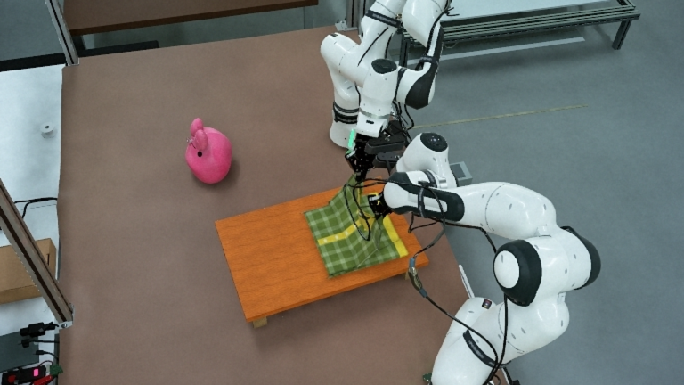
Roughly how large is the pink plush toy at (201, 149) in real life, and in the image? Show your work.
Physical size ≈ 16.4 cm
Edges: (187, 140), (228, 168)
Apparent size = √((228 - 187)² + (168 - 140)²) = 50 px
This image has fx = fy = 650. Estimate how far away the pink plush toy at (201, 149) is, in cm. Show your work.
Distance from the camera = focal length × physical size / apparent size = 650 × 16.4 / 50 = 213.2 cm
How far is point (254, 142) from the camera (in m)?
2.372
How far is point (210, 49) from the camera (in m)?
2.721
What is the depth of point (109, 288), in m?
1.953
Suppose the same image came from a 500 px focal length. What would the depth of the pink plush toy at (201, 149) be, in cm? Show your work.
Distance from the camera = focal length × physical size / apparent size = 500 × 16.4 / 50 = 164.0 cm
